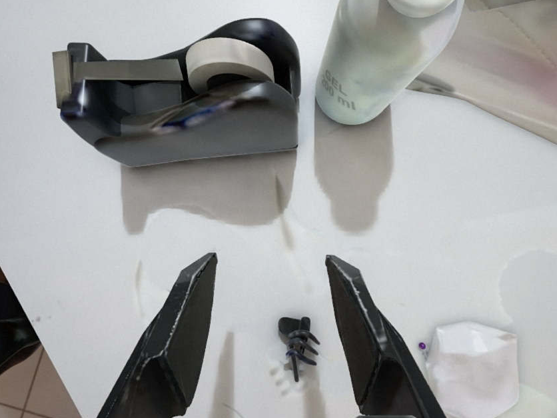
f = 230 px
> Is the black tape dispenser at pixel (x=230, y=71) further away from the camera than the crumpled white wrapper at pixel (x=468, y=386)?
No
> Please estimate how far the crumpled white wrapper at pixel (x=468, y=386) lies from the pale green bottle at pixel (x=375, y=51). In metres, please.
0.227
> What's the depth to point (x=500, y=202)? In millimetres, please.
188
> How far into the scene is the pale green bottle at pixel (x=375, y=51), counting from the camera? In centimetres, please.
11.0
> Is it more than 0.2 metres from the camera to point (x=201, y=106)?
No
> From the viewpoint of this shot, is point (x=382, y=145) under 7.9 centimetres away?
No
